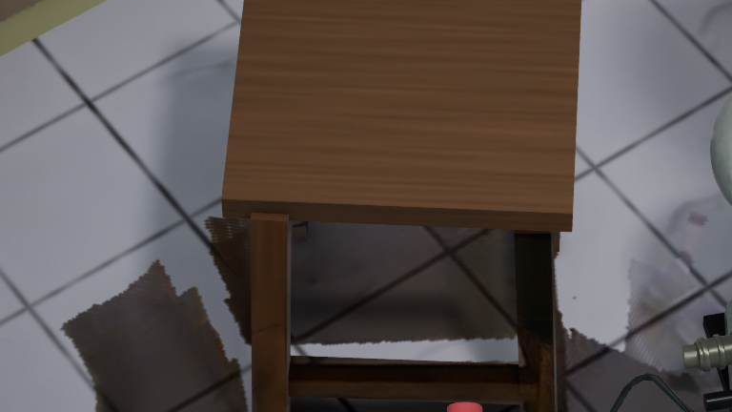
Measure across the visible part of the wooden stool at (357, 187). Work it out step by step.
Physical span ≈ 25.0 cm
Edge pixels: (223, 182), (573, 196)
Apparent span = √((573 - 223)² + (196 - 182)²) = 350 px
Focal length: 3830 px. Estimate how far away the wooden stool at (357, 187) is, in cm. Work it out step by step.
Depth = focal length · physical span / apparent span = 3830 · 25.0 / 350 = 273.6 cm
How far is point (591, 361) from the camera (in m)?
3.001
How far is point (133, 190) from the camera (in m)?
3.103
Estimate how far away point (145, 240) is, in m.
3.072
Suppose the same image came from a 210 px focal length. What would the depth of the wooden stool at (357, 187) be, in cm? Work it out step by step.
Depth = focal length · physical span / apparent span = 210 · 25.0 / 350 = 15.0 cm
